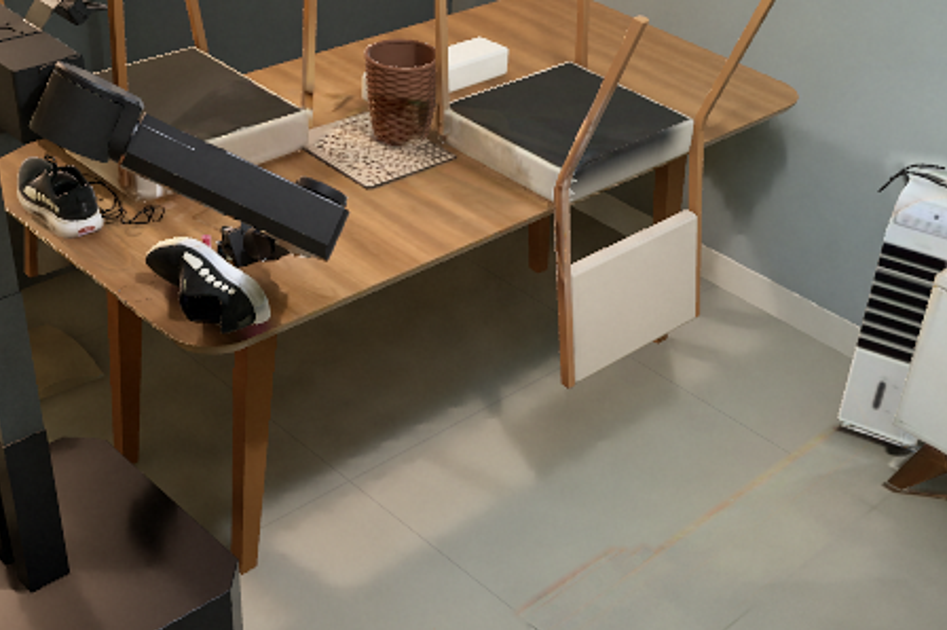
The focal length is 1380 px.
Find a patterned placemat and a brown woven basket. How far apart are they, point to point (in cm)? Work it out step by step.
Patterned placemat: pixel (347, 142), depth: about 301.6 cm
Brown woven basket: pixel (404, 81), depth: about 291.0 cm
Gap across the image: about 17.5 cm
Depth gap = 301.6 - 291.0 = 10.6 cm
Straight-line distance = sqrt(gap across the image^2 + depth gap^2) = sqrt(17.5^2 + 10.6^2) = 20.5 cm
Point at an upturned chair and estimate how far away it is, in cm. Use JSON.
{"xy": [571, 117], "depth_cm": 301.0}
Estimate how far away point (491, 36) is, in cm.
356.3
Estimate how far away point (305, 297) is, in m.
2.515
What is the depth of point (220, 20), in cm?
387.4
